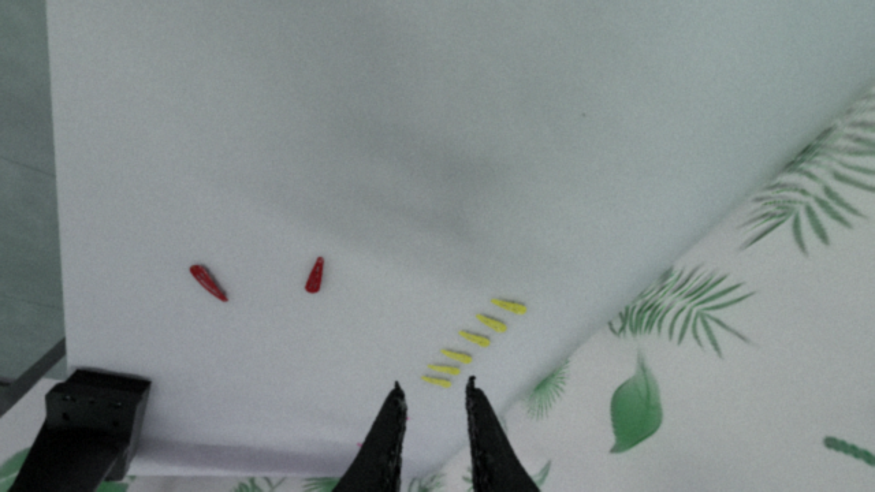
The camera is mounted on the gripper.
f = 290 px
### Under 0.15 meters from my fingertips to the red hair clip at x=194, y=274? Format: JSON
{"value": false}

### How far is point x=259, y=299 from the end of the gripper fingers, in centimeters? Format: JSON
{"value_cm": 24}

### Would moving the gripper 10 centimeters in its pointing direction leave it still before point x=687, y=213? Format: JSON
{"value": true}

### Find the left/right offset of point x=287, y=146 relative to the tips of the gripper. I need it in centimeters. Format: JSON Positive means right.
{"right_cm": -11}

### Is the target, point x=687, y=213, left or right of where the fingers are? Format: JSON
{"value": "right"}

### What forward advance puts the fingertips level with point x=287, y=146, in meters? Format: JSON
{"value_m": 0.15}

